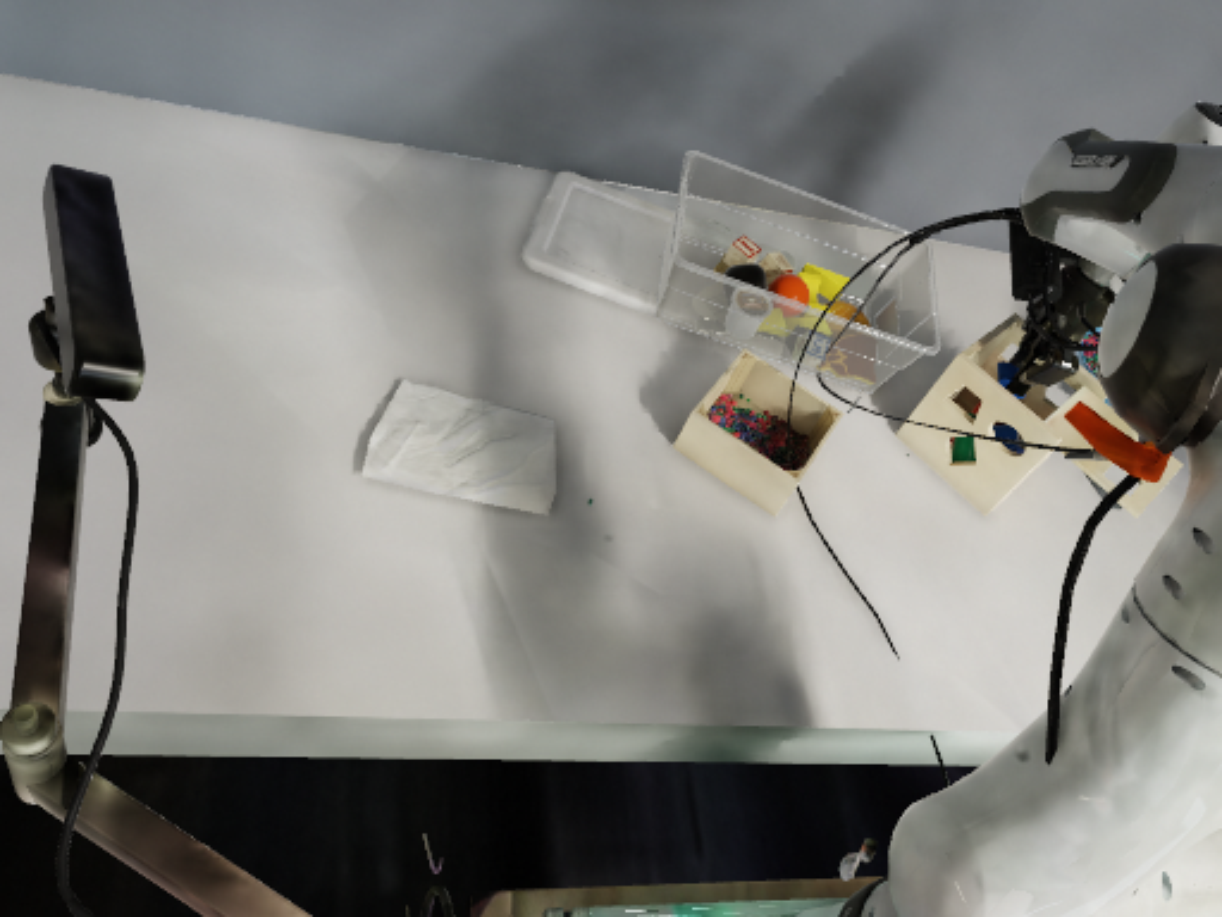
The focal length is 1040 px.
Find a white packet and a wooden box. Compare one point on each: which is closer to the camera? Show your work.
White packet: at (442, 452), depth ≈ 102.4 cm
Wooden box: at (772, 388), depth ≈ 117.2 cm
Depths: 102.4 < 117.2
Closer to the camera: white packet
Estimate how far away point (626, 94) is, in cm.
128.2
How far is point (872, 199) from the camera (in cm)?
145.4
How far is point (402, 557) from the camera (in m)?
0.947
